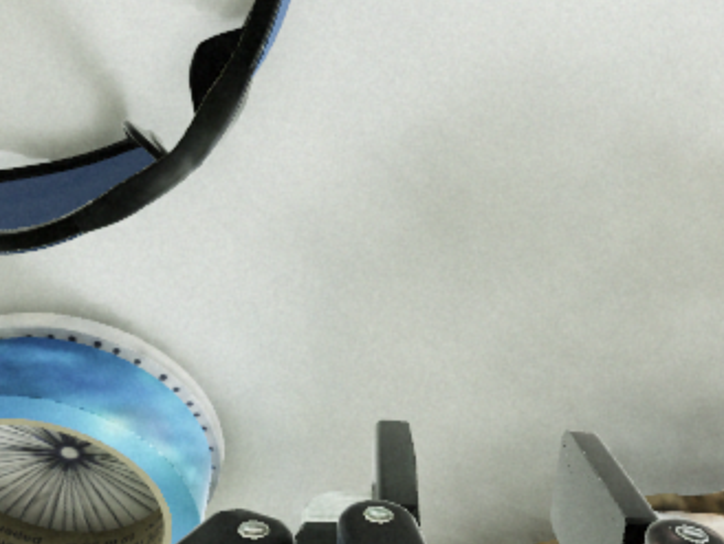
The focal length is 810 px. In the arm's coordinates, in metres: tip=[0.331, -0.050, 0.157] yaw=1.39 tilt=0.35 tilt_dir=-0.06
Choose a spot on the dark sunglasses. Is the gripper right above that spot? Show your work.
Dark sunglasses: at (144, 177)
Going straight down, the gripper lands at: (444, 271)
Offset right in the picture ≈ -0.072 m
Offset up in the picture ≈ 0.045 m
Picture right, in the arm's axes = (cos(yaw), sin(yaw)) = (cos(1.39), sin(1.39)) = (0.180, 0.984)
Picture up, in the arm's axes = (-sin(yaw), cos(yaw)) = (-0.984, 0.180)
Move = offset right × picture right + offset up × picture up = -0.072 × (0.180, 0.984) + 0.045 × (-0.984, 0.180) = (-0.057, -0.063) m
New position = tip + move = (0.331, -0.050) + (-0.057, -0.063) = (0.274, -0.113) m
Length of the move = √((-0.057)² + (-0.063)²) = 0.085 m
Lined up (within 0.02 m)? 0.085 ≥ 0.02, so no
